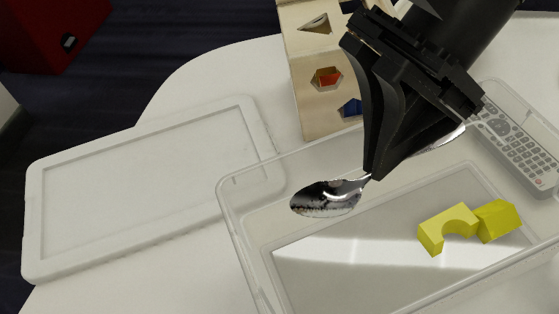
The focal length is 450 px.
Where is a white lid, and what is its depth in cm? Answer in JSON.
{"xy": [139, 197], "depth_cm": 58.5}
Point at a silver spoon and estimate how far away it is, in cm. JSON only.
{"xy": [323, 200], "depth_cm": 36.1}
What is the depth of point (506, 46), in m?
0.703
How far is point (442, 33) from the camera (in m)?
0.280
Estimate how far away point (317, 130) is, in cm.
61.0
